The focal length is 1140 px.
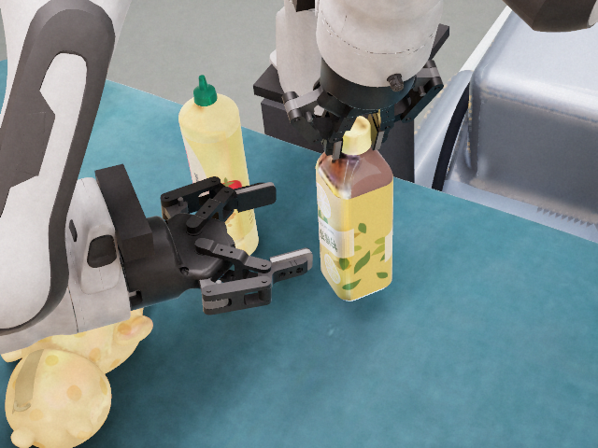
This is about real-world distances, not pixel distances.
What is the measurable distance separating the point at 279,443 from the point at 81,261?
0.27 m

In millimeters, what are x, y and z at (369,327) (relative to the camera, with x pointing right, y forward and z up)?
(71, 1148, -104)

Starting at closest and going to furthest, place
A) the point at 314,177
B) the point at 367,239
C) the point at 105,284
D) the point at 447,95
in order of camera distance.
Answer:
1. the point at 105,284
2. the point at 367,239
3. the point at 314,177
4. the point at 447,95

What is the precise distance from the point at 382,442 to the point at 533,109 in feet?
1.60

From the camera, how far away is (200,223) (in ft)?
3.30

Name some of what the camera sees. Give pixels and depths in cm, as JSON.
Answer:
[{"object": "yellow drink bottle", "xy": [341, 197], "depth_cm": 101.5}]

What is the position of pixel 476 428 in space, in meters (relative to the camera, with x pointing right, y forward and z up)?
(0.165, 1.057, -0.190)

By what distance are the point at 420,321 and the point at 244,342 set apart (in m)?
0.18

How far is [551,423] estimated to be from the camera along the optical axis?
3.463 feet

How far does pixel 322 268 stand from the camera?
113.4cm

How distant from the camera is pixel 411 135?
59.07 inches

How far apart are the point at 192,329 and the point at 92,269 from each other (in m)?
0.25

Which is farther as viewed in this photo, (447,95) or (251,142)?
(447,95)

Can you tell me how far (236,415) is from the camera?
1088 millimetres

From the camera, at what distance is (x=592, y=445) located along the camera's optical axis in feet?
3.40

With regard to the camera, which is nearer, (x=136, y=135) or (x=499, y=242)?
(x=499, y=242)

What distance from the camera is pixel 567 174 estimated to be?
1389 mm

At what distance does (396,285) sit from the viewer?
3.879 ft
